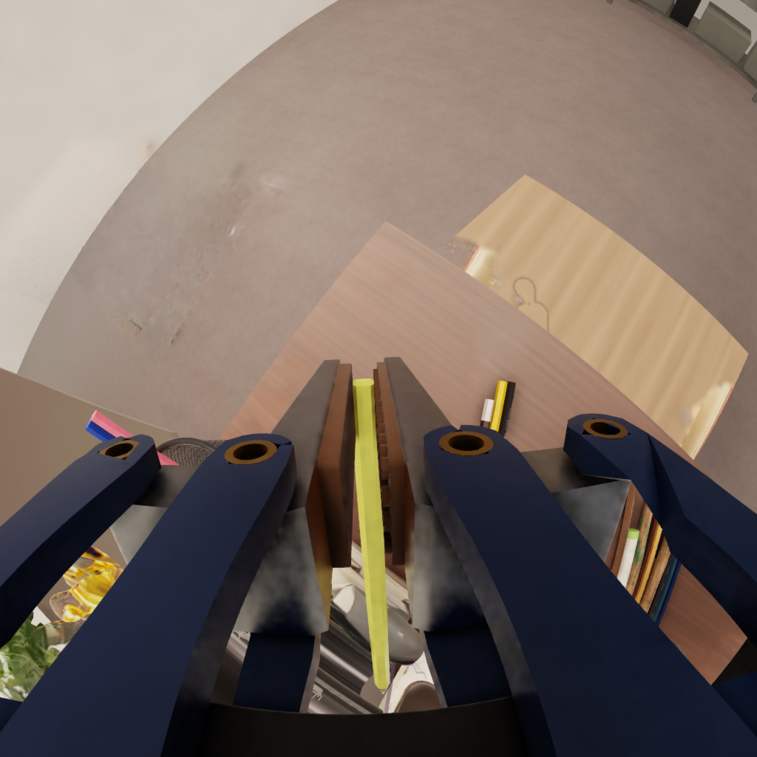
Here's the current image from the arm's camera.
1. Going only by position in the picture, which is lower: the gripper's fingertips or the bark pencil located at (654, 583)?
The bark pencil located at (654, 583).
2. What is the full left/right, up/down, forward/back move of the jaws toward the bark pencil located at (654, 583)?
Right 23.6 centimetres, down 19.4 centimetres, forward 6.4 centimetres.
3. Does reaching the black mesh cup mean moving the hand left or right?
Left.
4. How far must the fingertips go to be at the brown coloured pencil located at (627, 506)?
Approximately 26.8 centimetres.
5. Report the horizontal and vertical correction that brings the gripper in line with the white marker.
Right 21.2 centimetres, down 15.2 centimetres.
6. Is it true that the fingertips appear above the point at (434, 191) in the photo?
No.
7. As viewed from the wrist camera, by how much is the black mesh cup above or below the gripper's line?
Down 5.9 centimetres.
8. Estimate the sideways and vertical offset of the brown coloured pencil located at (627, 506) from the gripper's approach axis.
Right 20.7 centimetres, down 13.4 centimetres.
